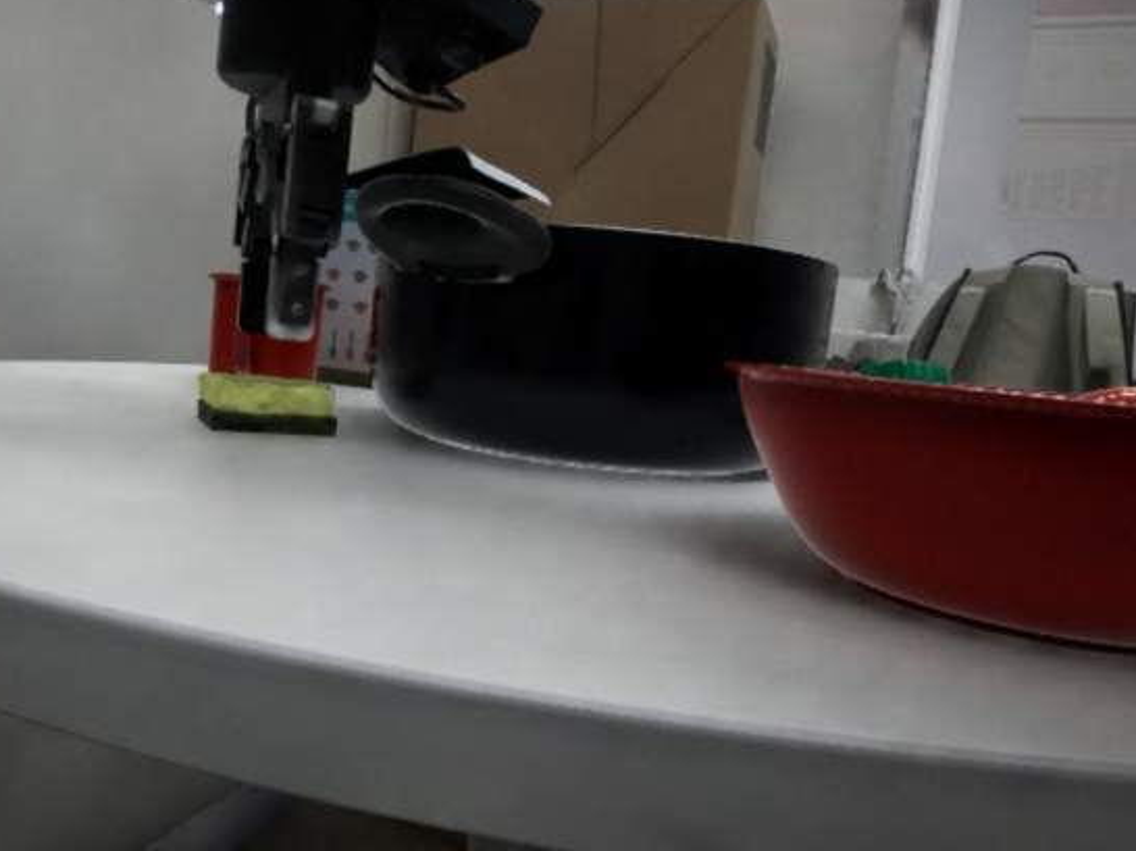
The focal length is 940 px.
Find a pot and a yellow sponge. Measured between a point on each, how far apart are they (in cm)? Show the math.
Pot: at (465, 277), depth ≈ 38.9 cm
Yellow sponge: at (265, 396), depth ≈ 44.2 cm
Gap in the image plane ≈ 10.4 cm
Depth gap = 44.2 − 38.9 = 5.3 cm
Straight-line distance = √(gap in the image plane² + depth gap²) = √(10.4² + 5.3²) = 11.7 cm
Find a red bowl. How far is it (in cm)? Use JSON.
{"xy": [958, 535], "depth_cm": 20.3}
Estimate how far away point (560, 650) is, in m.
0.18
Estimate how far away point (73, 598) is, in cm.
17.8
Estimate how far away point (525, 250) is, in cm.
36.8
